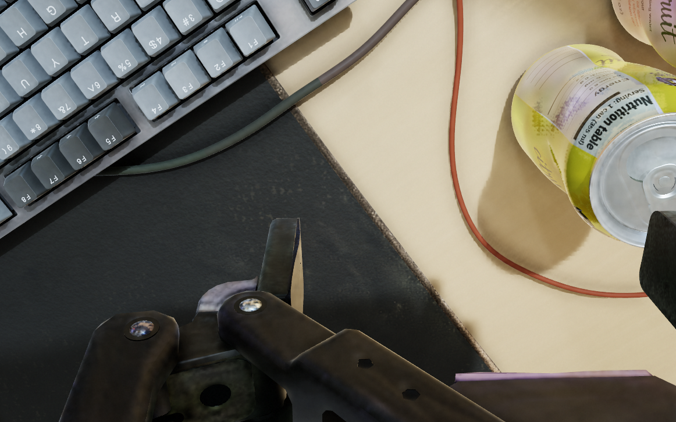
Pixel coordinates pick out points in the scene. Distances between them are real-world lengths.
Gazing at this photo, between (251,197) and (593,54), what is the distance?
191 millimetres

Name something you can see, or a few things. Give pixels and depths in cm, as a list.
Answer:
- keyboard cable (249, 129): 34.1 cm
- mouse cable (459, 4): 31.7 cm

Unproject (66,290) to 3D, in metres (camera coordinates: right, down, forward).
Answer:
(-0.166, 0.049, 0.390)

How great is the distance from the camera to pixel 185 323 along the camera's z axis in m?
0.40

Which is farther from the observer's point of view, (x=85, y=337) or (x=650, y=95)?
(x=85, y=337)

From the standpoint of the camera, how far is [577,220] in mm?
370

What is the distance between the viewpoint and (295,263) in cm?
13.5

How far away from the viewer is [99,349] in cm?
10.4

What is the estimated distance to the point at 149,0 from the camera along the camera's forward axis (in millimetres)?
291

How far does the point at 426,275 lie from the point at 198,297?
13.9 cm

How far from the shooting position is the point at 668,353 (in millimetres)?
406

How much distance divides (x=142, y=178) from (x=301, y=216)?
92mm

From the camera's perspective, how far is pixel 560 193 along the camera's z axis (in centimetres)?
36.4

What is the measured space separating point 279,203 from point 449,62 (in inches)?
4.79

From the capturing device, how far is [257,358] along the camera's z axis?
0.10 meters

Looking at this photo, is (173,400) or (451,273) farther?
(451,273)

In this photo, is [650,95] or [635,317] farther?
[635,317]

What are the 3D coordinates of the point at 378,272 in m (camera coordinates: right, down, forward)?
(0.024, 0.037, 0.382)
